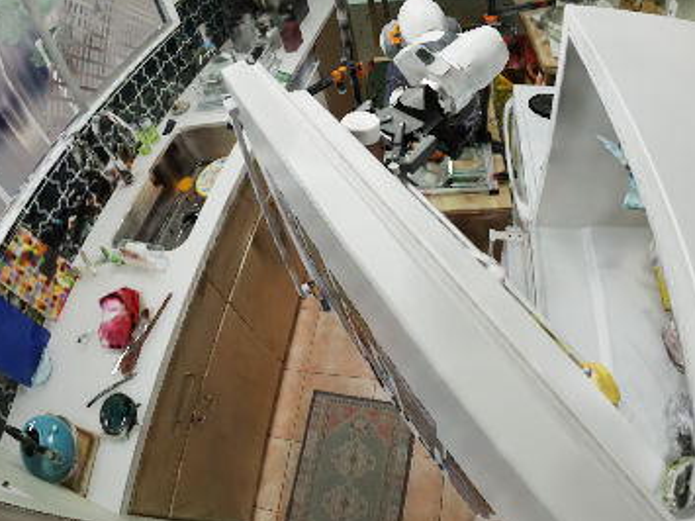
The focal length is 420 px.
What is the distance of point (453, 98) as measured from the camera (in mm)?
575

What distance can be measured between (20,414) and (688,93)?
1.89 meters

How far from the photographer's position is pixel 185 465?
1208 millimetres

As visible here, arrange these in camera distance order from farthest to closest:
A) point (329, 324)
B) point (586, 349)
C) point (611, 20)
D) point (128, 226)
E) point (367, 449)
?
point (329, 324) → point (367, 449) → point (128, 226) → point (586, 349) → point (611, 20)

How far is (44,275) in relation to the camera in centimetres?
128.6

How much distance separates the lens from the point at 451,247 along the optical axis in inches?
14.27

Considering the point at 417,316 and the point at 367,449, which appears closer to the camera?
the point at 417,316

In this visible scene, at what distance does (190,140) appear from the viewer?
1928mm

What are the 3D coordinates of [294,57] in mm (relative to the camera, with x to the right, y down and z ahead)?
(-300, -1064, 2040)

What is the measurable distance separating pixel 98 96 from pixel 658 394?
2180mm

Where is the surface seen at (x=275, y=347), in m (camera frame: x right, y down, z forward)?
(-0.340, 0.405, 1.918)

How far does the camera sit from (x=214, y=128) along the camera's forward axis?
6.050 ft

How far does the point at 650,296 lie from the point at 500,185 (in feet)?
2.93

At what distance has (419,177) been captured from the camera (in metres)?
1.53

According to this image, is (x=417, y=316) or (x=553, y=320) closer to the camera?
(x=417, y=316)

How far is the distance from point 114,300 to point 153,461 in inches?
20.24

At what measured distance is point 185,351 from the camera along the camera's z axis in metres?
1.26
